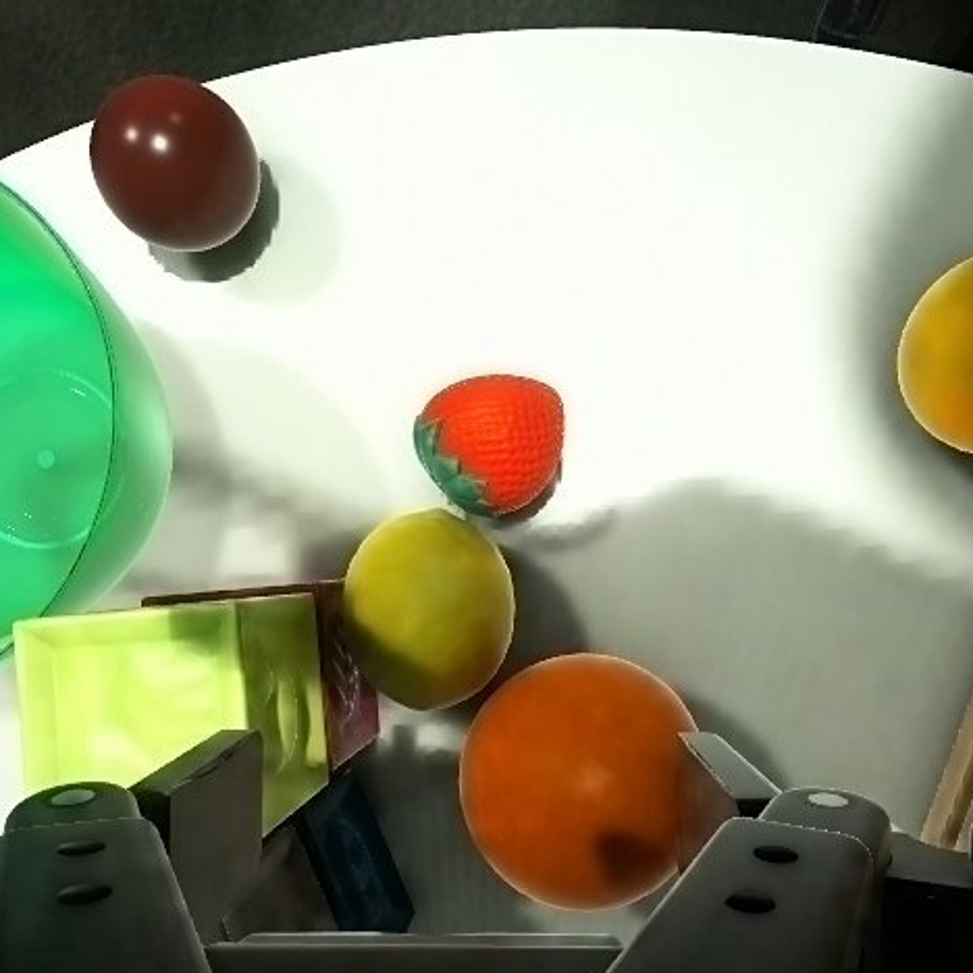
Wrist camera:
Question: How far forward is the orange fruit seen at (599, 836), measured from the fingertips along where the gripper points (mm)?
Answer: 69 millimeters

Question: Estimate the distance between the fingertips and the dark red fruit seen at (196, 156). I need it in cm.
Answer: 21.0 centimeters

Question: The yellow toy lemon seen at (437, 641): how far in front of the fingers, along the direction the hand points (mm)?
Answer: 93 millimeters

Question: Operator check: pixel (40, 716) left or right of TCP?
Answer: left

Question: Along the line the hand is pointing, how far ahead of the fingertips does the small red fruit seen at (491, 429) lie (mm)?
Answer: 104 millimeters

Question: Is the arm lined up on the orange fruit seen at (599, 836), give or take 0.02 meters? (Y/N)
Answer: N

